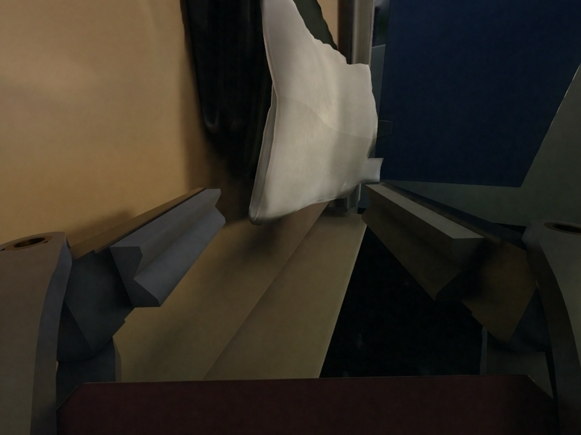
Seen from the camera, the folded white towel seen at 300,129 lies at a depth of 133 mm.
Seen from the camera, pixel 412,217 lies at a depth of 64 mm.
Seen from the camera, pixel 134,36 lies at a depth of 117 mm.
Seen from the camera, pixel 278,14 lies at a depth of 119 mm.
Seen from the camera, pixel 244,303 lies at a depth of 253 mm.
Seen from the camera, pixel 143,207 lies at a depth of 134 mm.
The distance from pixel 227,335 to pixel 280,86 is 252 mm.
